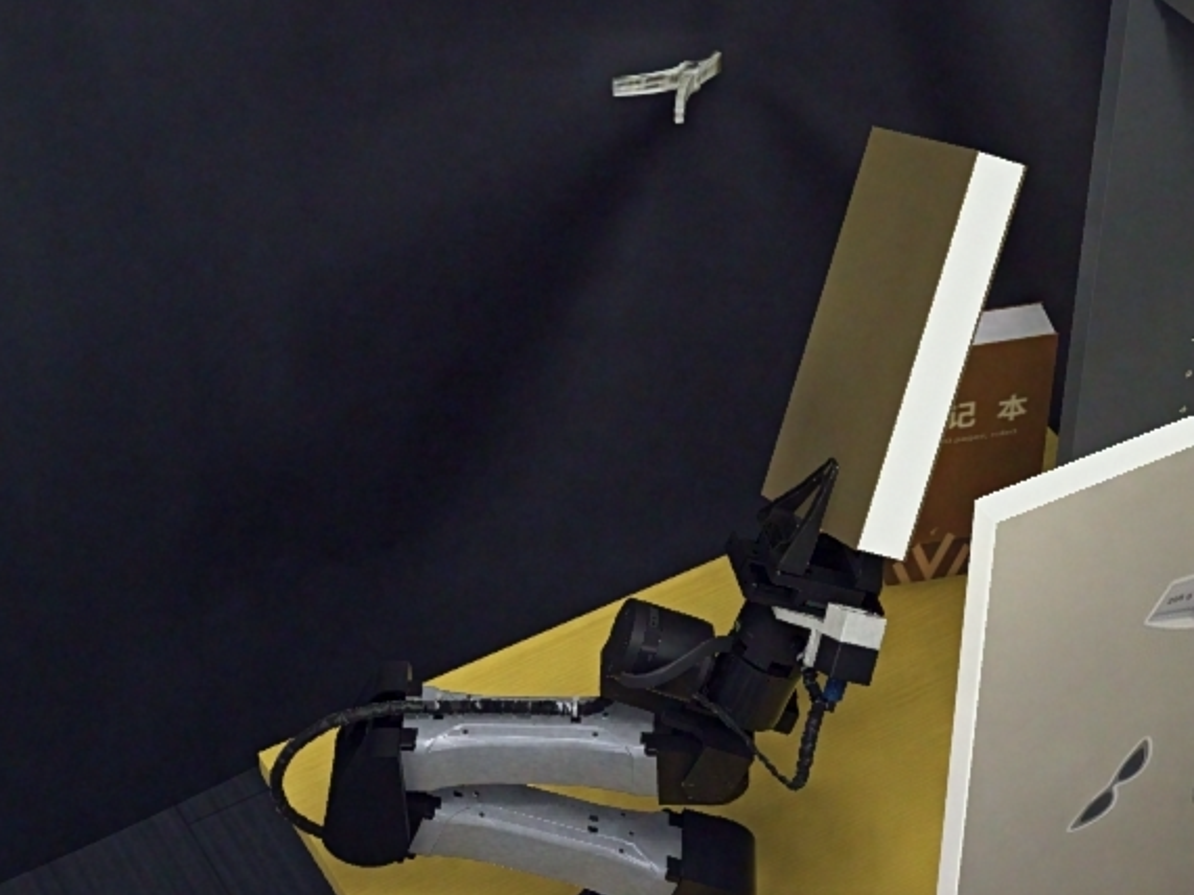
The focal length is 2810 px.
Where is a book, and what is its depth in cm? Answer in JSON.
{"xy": [862, 421], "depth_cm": 182.5}
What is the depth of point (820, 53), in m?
2.635
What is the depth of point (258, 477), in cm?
302.3
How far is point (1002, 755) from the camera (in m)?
1.339
